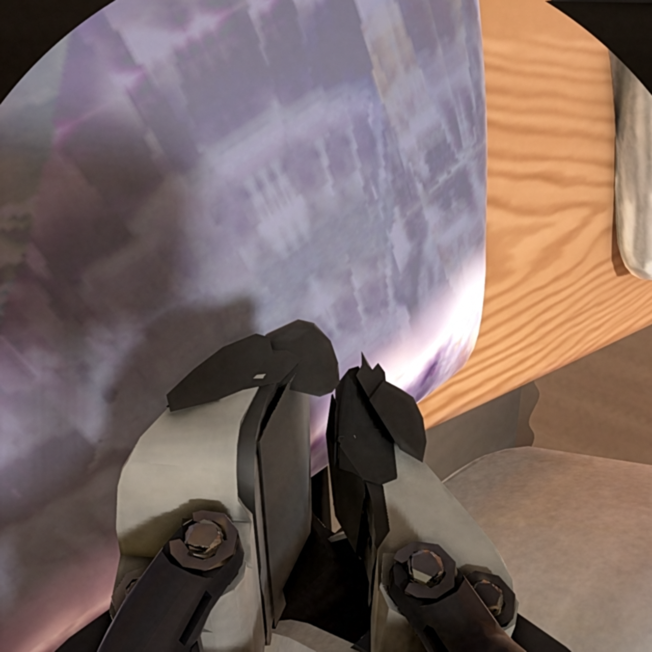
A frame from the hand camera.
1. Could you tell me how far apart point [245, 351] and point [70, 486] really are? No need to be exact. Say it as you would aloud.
Seven centimetres.
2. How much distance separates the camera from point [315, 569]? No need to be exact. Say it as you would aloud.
Thirteen centimetres.
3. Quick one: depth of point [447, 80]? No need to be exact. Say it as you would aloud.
Nineteen centimetres.
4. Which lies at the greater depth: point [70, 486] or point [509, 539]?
Point [509, 539].
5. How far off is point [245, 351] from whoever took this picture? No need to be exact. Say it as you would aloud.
Eleven centimetres.
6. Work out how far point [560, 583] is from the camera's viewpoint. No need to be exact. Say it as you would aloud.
Twenty-eight centimetres.
